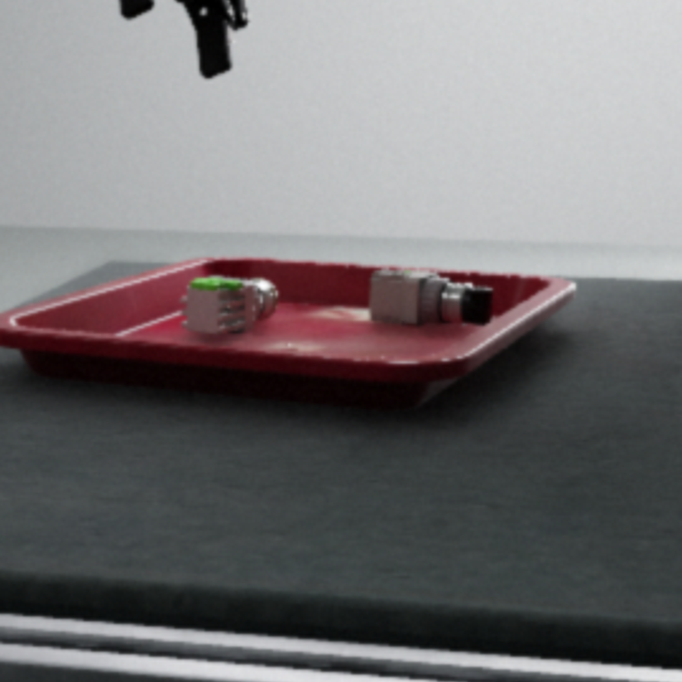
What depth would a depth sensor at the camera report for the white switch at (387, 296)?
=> Approx. 97.4 cm
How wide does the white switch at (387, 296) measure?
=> Approx. 3.0 cm
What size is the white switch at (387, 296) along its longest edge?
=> Approx. 7.4 cm
